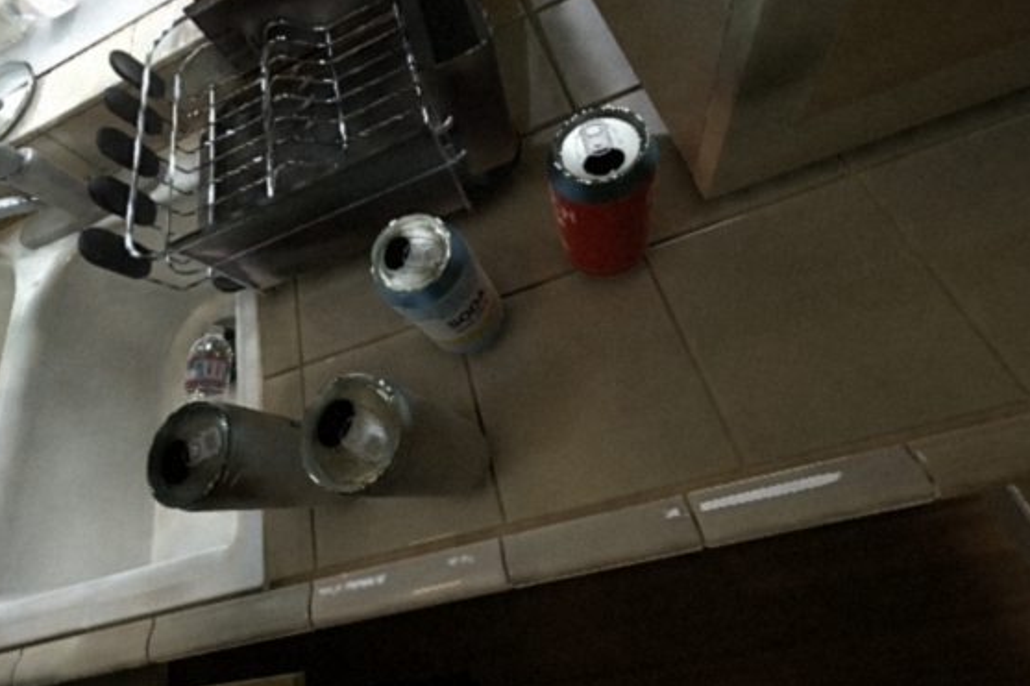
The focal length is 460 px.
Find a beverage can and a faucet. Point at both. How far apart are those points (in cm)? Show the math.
Beverage can: at (200, 435), depth ≈ 24.5 cm
Faucet: at (65, 220), depth ≈ 62.9 cm
Gap across the image ≈ 43.8 cm
Depth gap = 62.9 - 24.5 = 38.4 cm
Total distance = sqrt(gap across the image^2 + depth gap^2) = sqrt(43.8^2 + 38.4^2) = 58.2 cm
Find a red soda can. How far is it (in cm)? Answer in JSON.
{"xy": [614, 148], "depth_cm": 26.8}
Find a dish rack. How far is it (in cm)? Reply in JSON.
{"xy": [245, 17], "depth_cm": 51.5}
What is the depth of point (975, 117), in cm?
32.0
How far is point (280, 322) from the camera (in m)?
0.46
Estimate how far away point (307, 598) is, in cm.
34.8
